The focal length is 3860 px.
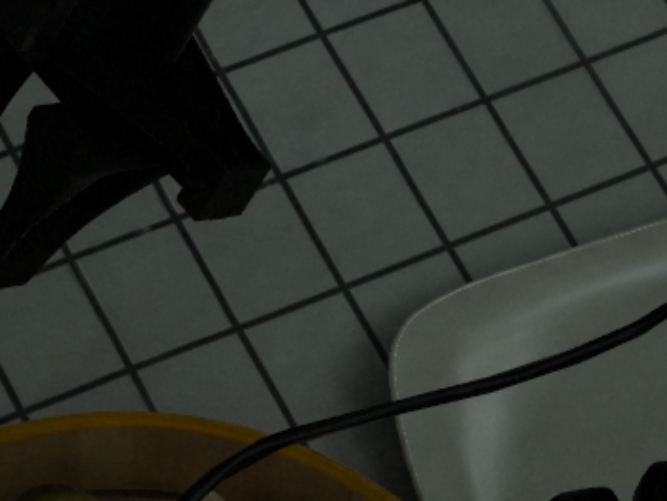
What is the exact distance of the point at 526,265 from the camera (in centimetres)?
127.5

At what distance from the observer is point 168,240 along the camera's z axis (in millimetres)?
1296

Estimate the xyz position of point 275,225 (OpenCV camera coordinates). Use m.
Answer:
(-0.020, -0.008, 1.302)

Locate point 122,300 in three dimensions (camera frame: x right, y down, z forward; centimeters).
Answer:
(-7.0, 1.6, 128.2)

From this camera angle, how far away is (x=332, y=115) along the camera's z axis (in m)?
1.326

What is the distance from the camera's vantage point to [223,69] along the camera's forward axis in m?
1.333

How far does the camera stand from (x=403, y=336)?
125.0cm

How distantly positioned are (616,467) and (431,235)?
10.8 centimetres

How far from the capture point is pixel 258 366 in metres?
1.272

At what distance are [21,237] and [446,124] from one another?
26.5 centimetres

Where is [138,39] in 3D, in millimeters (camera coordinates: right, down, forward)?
(-54, -58, 1064)

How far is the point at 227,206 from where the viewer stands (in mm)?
1067

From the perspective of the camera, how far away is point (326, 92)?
52.41 inches

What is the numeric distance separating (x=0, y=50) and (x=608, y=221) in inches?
11.08

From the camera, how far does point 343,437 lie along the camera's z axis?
1.260 m
